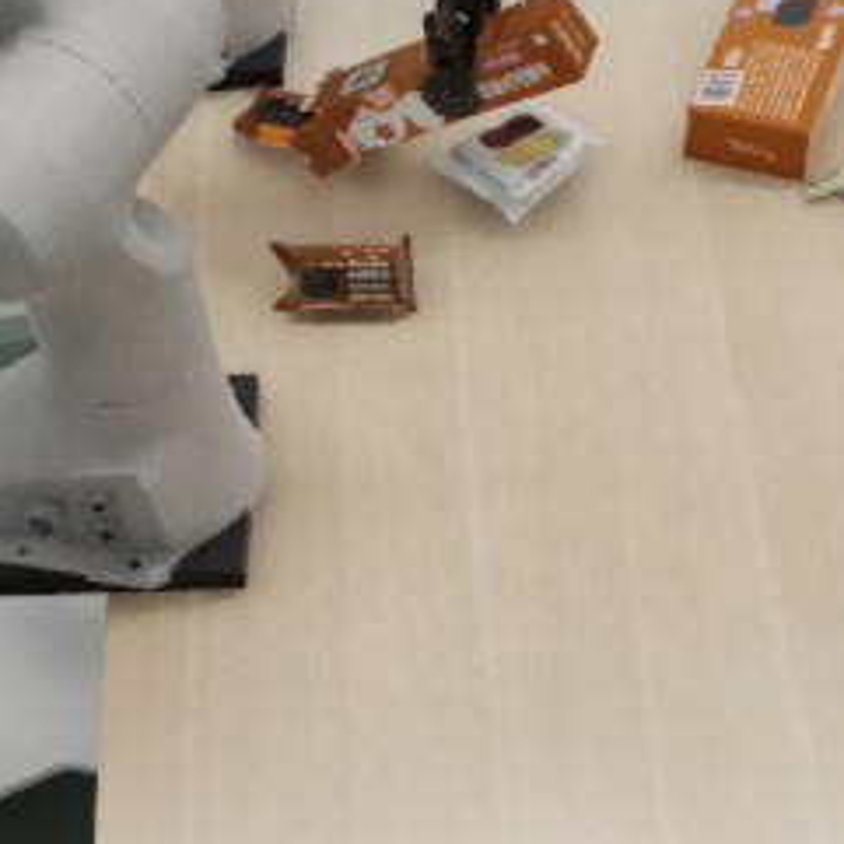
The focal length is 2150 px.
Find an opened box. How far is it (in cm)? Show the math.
Pixel: (407, 96)
Edges: (291, 137), (587, 26)
Size in the image = √((587 - 291)² + (137 - 26)²) = 316 px
Physical size ≈ 24.8 cm
Distance = focal length · physical size / size in the image = 2150 · 24.8 / 316 = 168.7 cm
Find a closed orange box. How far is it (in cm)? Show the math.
Pixel: (772, 43)
Edges: (718, 36), (839, 83)
Size in the image = √((839 - 718)² + (83 - 36)²) = 130 px
Physical size ≈ 10.0 cm
Distance = focal length · physical size / size in the image = 2150 · 10.0 / 130 = 165.4 cm
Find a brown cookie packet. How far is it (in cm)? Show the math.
Pixel: (355, 278)
Edges: (291, 279), (413, 272)
Size in the image = √((413 - 291)² + (279 - 272)²) = 122 px
Physical size ≈ 8.8 cm
Distance = focal length · physical size / size in the image = 2150 · 8.8 / 122 = 155.1 cm
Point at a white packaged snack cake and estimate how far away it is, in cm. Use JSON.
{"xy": [499, 169], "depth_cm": 162.1}
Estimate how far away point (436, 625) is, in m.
1.381
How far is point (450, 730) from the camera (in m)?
1.326
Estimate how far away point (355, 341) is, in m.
1.561
